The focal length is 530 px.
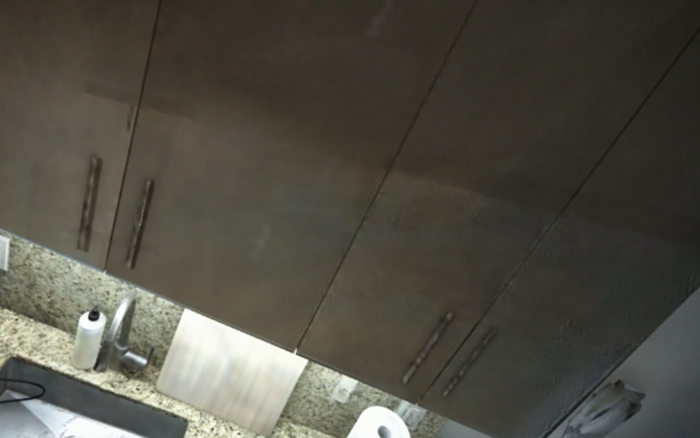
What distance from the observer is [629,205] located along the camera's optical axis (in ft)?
2.653

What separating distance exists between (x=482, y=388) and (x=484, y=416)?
0.078m

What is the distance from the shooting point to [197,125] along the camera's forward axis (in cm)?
83.2

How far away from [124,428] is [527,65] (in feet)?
4.792

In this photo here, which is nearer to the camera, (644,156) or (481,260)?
(644,156)

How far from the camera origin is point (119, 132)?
0.856 metres

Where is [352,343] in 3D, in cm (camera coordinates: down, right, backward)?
(24.0, 0.4, -101.7)

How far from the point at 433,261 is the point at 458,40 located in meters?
0.362

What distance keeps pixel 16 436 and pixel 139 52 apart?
1.193 m

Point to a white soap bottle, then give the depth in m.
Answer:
(85, 352), 1.422 m

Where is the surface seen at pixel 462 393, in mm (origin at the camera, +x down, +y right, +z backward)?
(342, 221, -1043)

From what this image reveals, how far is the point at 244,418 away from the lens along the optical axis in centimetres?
150.7

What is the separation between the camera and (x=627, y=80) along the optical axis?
0.721 metres

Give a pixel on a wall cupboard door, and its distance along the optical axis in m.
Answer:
(673, 188), 0.787 m

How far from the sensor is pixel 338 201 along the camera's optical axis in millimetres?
868

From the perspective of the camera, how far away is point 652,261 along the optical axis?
85.0 cm

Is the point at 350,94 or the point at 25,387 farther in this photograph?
the point at 25,387

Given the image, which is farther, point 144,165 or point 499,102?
point 144,165

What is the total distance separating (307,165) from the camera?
0.842 metres
